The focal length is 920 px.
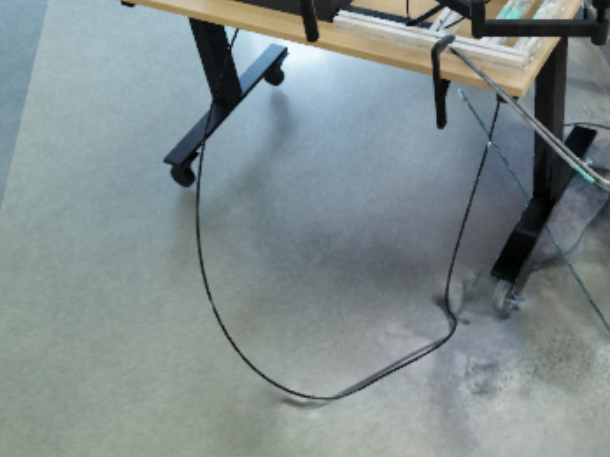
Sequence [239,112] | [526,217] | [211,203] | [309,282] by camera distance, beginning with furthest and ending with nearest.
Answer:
[239,112] → [211,203] → [309,282] → [526,217]

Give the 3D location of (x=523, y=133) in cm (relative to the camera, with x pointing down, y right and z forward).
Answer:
(-29.9, 69.0, 286.6)

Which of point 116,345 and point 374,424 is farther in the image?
point 116,345

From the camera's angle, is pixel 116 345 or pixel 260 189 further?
pixel 260 189

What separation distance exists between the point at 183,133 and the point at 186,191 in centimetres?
29.0

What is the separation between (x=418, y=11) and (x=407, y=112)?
927mm

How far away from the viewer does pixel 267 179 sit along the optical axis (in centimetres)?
292.3

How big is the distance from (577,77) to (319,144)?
88.8 centimetres

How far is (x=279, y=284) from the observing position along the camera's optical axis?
262.0cm

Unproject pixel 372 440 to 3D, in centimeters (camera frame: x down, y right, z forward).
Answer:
(51.2, 16.4, 223.8)

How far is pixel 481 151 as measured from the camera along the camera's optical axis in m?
2.845

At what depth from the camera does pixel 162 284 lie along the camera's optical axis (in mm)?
2696

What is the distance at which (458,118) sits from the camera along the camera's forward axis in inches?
116.82

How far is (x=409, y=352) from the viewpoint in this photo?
2.389 m

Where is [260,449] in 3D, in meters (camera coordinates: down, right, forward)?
(0.539, -0.109, 2.277)

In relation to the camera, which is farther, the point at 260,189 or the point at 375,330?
the point at 260,189

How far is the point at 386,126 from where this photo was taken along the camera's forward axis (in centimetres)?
299.7

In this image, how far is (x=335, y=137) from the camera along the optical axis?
3.004 meters

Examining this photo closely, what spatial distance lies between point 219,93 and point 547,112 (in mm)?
1108

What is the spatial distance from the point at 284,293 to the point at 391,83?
94.9 cm

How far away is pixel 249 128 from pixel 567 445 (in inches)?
59.53

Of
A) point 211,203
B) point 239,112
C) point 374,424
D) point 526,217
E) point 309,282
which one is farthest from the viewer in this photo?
point 239,112

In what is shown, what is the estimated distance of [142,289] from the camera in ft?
8.843
